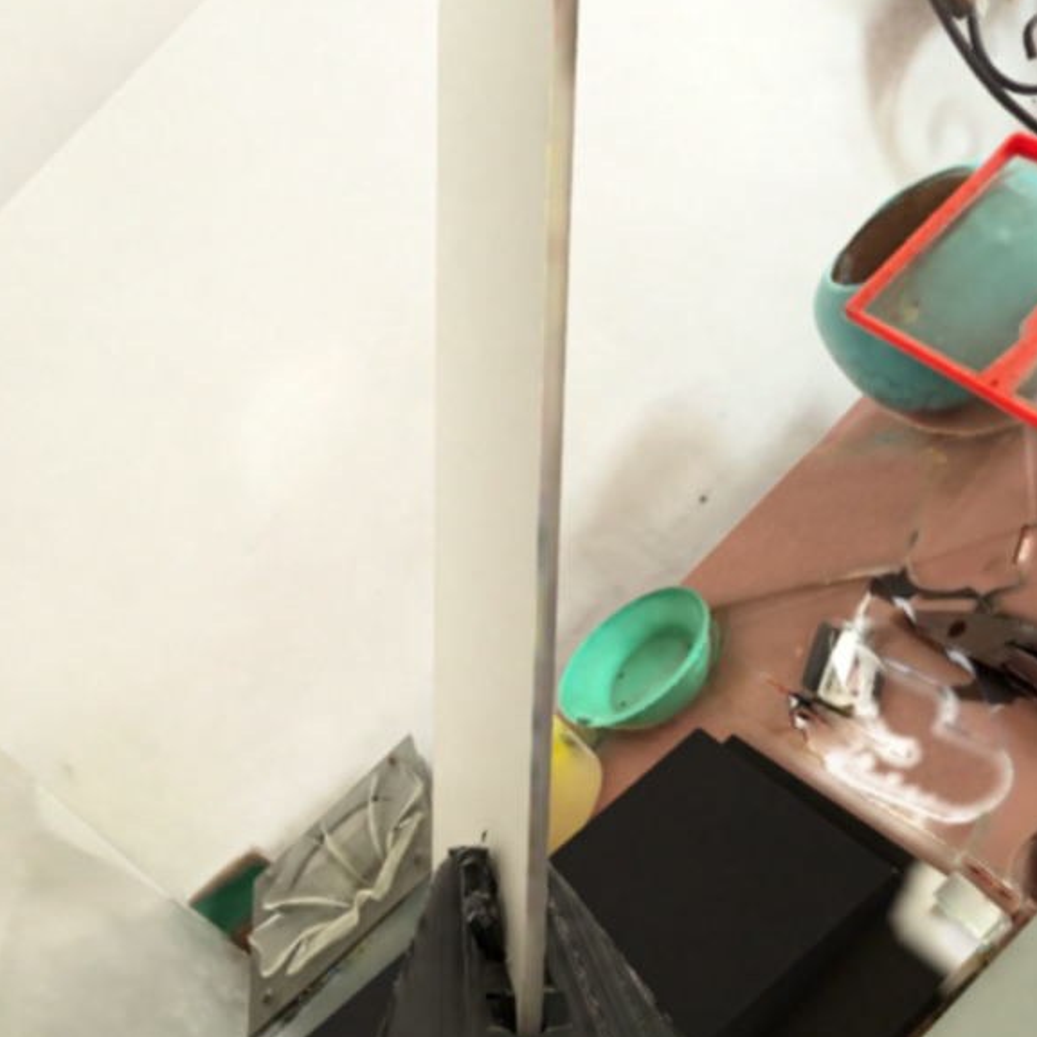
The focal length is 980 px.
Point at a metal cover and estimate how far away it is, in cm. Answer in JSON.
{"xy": [490, 559], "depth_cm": 8.1}
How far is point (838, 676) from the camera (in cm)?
54.6
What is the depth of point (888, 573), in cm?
58.9
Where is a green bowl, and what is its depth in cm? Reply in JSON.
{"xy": [650, 676], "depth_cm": 68.3}
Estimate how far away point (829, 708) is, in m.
0.546
